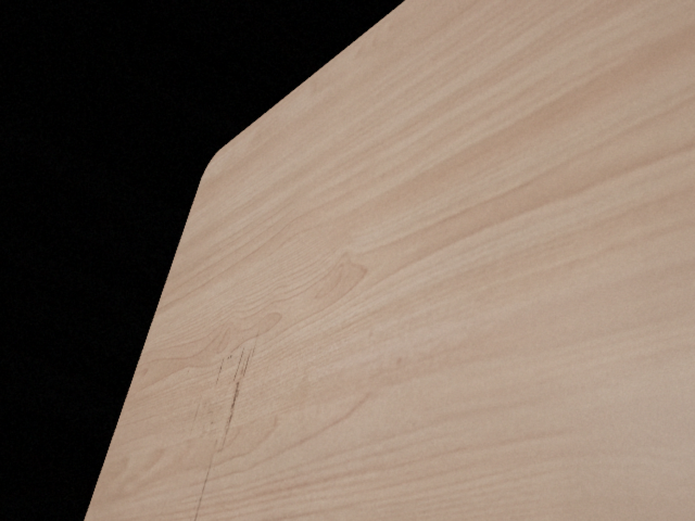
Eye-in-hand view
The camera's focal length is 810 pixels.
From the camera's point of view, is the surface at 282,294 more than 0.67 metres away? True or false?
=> False
